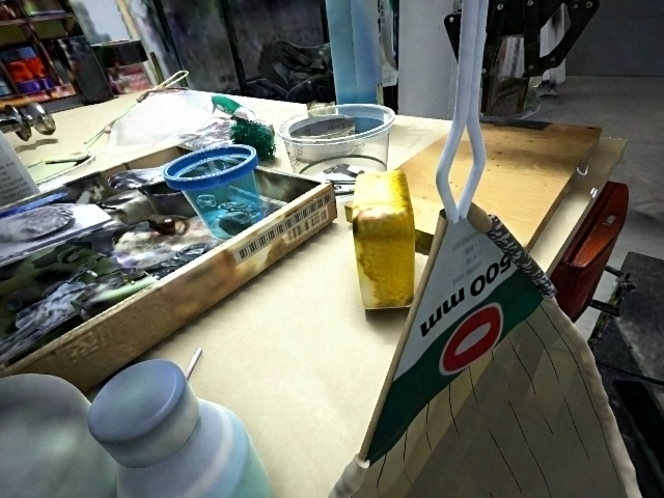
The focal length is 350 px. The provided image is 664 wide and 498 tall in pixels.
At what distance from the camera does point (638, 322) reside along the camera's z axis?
48.43 inches

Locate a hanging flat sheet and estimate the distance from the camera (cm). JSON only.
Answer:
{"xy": [470, 418], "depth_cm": 10.9}

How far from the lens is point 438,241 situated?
8.0 cm

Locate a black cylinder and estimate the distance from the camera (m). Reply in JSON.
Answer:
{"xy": [89, 84], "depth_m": 0.935}

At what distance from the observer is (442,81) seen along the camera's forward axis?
2107 millimetres

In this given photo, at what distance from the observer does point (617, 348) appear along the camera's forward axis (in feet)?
3.81

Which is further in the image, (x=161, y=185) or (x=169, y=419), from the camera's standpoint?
(x=161, y=185)

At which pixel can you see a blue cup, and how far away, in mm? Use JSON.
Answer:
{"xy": [225, 186], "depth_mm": 263}

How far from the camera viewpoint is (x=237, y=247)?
0.23m

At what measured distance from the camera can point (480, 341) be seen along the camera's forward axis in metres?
0.10

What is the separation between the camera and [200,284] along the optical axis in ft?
0.73

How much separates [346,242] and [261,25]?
1769 millimetres

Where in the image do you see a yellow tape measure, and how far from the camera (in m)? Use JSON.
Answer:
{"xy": [387, 224], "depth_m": 0.178}

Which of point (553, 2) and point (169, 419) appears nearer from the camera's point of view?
point (169, 419)

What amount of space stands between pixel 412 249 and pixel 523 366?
0.271ft

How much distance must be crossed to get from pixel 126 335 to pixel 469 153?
1.079 feet

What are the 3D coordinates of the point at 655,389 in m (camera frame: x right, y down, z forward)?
(0.978, 0.425, 1.034)

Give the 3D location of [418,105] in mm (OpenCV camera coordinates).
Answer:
(508, -839, 2017)

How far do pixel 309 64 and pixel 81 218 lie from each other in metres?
1.34

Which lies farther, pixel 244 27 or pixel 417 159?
pixel 244 27

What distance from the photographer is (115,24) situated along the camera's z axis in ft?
4.13
